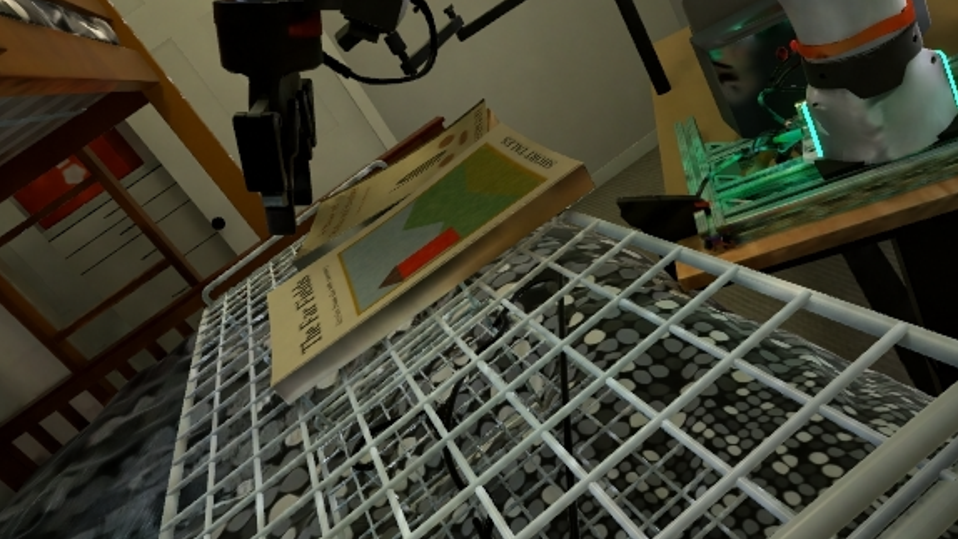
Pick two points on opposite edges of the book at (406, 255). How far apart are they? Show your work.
True span ~ 18.7 cm
Edge pixels: (272, 352), (552, 151)
Apparent span = sqrt((552 - 272)**2 + (352 - 151)**2) = 345 px
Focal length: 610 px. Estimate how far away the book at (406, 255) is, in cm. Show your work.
Depth = focal length * true span / apparent span = 610 * 18.7 / 345 = 33.1 cm
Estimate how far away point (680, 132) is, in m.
1.13
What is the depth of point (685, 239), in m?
0.92
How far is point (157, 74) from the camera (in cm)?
157.7
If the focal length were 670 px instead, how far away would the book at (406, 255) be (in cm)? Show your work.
Depth = focal length * true span / apparent span = 670 * 18.7 / 345 = 36.3 cm
